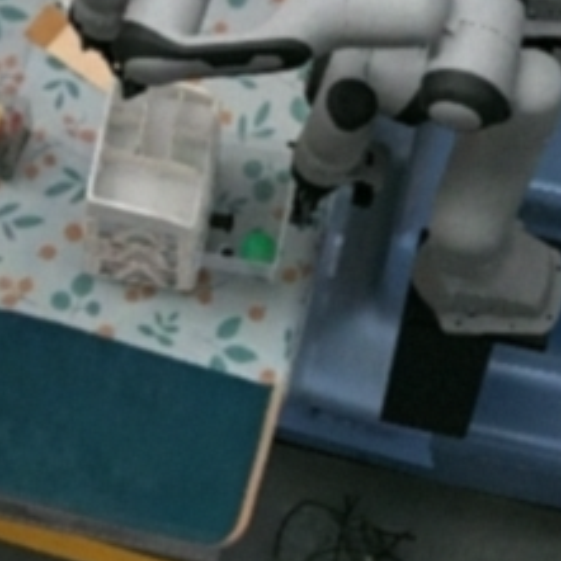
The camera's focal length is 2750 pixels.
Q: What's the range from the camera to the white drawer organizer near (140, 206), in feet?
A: 12.5
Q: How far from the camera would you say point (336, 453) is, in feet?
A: 14.9
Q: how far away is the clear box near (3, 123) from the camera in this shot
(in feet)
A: 12.9
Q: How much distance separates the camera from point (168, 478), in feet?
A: 12.7
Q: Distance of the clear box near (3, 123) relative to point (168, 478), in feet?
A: 1.8
